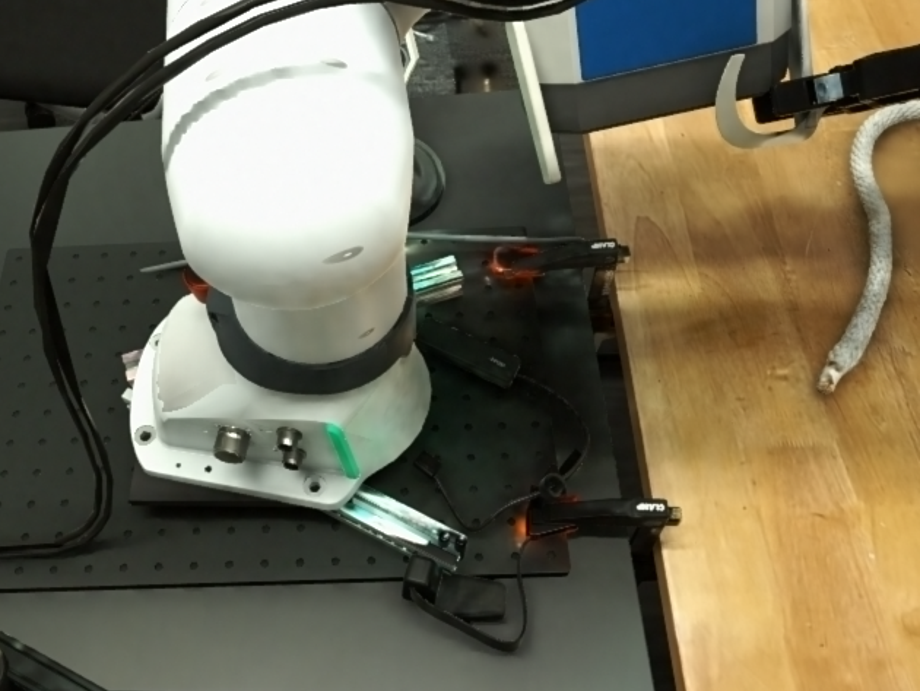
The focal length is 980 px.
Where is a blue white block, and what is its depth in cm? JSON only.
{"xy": [659, 62], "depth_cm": 64.3}
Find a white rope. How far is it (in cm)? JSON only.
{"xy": [871, 308], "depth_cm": 79.2}
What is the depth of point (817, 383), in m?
0.77
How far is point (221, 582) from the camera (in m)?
0.70
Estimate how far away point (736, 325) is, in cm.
81.1
